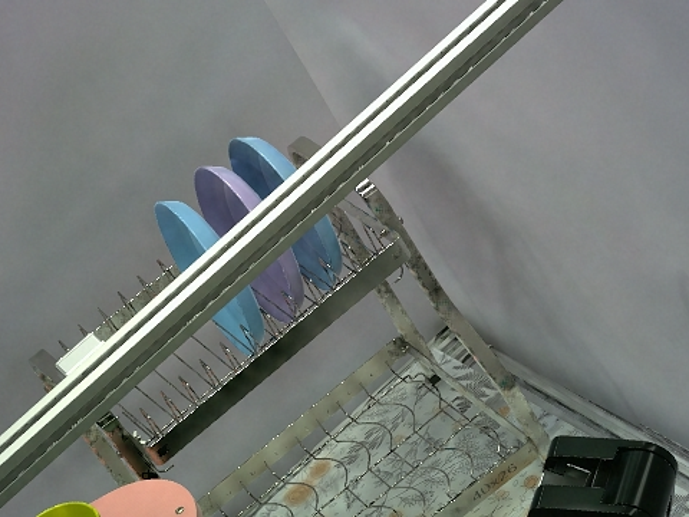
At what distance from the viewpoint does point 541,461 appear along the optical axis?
143.01 inches

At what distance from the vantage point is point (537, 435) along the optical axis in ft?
11.777

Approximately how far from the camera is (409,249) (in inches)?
137.27

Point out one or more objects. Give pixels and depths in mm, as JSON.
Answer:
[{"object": "silver metal dish rack", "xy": [234, 389], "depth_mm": 3386}]

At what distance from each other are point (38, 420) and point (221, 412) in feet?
3.391

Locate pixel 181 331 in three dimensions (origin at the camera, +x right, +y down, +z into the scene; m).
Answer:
(-0.124, 0.055, 2.380)

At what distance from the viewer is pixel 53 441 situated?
2356 mm

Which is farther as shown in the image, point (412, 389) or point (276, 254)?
point (412, 389)

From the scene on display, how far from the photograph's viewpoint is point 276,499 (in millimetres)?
3809

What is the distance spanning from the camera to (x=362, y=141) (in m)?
2.417

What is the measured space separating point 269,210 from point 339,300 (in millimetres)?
1001

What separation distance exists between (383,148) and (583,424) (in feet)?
4.250

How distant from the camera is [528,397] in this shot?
3.752 m

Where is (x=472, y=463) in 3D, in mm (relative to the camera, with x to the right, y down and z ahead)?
(149, 237, 3631)

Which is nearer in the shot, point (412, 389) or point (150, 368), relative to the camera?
point (150, 368)

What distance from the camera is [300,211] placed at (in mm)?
2417

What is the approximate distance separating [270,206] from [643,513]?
0.670m
